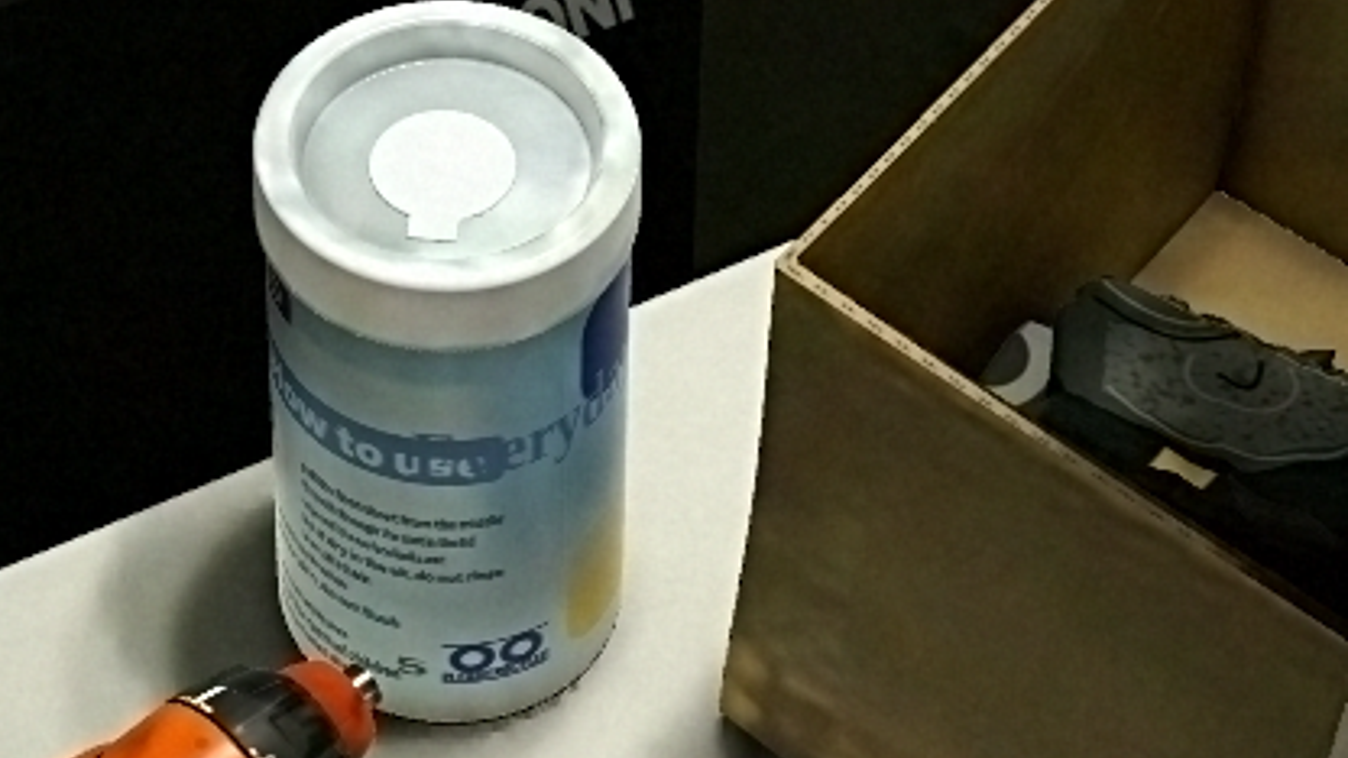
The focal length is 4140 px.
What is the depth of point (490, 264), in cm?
112.2
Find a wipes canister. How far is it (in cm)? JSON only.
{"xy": [500, 584], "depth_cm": 122.5}
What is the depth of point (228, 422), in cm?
232.9
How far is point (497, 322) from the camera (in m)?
1.131
